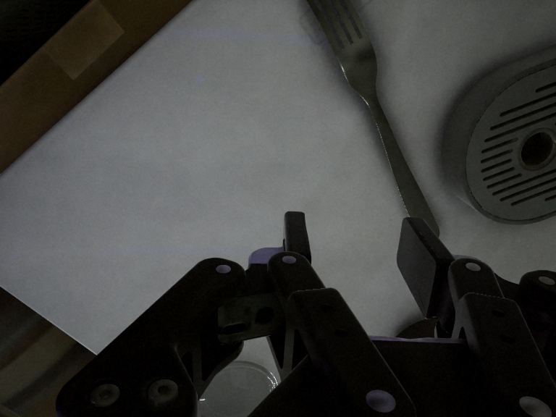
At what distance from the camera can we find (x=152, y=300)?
0.321m

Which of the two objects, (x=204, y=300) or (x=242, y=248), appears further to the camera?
(x=242, y=248)

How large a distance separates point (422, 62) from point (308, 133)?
0.084 metres

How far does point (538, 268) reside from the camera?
0.363 m

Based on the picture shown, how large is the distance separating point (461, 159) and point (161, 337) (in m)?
0.240

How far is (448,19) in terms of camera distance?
0.273m

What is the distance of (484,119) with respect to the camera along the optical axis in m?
0.271

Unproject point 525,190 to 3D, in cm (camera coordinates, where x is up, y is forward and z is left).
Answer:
(1.3, 31.1, -17.3)

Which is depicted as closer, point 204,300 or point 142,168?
point 204,300

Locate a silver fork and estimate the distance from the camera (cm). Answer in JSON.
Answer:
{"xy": [358, 72], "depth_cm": 26.0}

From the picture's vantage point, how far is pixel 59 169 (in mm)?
274

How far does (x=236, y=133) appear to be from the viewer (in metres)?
0.282

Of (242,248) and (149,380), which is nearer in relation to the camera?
(149,380)

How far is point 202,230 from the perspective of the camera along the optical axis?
1.001 ft

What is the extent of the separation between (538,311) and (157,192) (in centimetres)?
22.9

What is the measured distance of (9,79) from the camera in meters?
0.289

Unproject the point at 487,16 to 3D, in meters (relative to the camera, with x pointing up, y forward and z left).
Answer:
(0.119, 0.276, -0.130)

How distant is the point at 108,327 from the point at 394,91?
25.9cm
